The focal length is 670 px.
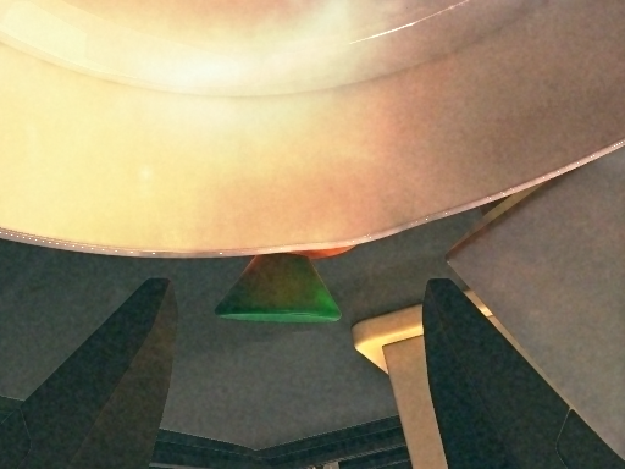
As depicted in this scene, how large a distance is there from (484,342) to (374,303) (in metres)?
0.145

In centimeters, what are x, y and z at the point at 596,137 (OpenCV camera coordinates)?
(3.8, -1.3, 9.1)

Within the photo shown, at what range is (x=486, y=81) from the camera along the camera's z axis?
0.098m

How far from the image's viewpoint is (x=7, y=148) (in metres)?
0.079

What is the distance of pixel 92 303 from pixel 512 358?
131mm

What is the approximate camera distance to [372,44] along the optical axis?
100mm

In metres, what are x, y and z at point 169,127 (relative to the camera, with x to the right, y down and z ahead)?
(-0.020, -0.015, 0.094)

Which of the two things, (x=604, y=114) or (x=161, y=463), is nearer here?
(x=604, y=114)

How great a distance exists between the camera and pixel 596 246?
4.74 inches

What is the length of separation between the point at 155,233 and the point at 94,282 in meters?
0.096

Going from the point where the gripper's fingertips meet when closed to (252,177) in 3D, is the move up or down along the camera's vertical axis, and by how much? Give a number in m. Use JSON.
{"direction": "up", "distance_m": 0.018}

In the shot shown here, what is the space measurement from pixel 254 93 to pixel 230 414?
0.306m

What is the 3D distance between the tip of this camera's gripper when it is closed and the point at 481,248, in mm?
41

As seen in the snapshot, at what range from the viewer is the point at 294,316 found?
12.8 centimetres

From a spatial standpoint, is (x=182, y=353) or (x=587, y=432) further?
(x=182, y=353)

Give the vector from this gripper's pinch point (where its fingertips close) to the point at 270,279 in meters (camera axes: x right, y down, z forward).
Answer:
(-0.005, -0.002, -0.003)

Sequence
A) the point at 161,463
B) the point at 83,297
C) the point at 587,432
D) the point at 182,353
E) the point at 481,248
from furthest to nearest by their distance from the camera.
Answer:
1. the point at 161,463
2. the point at 182,353
3. the point at 83,297
4. the point at 481,248
5. the point at 587,432

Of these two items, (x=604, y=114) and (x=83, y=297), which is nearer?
(x=604, y=114)

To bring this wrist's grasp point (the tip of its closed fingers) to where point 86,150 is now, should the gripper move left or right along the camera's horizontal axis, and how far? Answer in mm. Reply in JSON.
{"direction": "left", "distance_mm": 27}

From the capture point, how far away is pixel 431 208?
99 millimetres

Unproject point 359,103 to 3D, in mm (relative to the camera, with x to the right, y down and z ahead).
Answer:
(7, -20, 101)

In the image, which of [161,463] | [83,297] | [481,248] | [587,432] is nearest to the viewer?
[587,432]

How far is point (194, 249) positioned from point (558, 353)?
0.083 meters

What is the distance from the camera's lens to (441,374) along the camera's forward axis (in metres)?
0.107

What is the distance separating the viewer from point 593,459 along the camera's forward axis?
7.8 centimetres

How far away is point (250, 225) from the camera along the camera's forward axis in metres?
0.096

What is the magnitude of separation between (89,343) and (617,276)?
0.296ft
